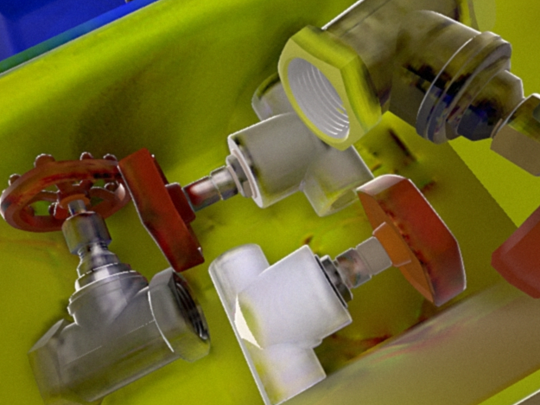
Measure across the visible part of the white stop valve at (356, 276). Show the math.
True size ≈ 9.0 cm
Edge pixels: (236, 335), (450, 231)
Size in the image = √((450 - 236)² + (335 - 231)²) = 238 px
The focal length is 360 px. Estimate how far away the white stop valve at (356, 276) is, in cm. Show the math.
Depth = focal length · true size / size in the image = 360 · 9.0 / 238 = 13.6 cm
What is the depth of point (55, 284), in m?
0.170
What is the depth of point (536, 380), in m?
0.088
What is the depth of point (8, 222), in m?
0.161
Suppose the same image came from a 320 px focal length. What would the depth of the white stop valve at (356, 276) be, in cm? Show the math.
Depth = focal length · true size / size in the image = 320 · 9.0 / 238 = 12.1 cm
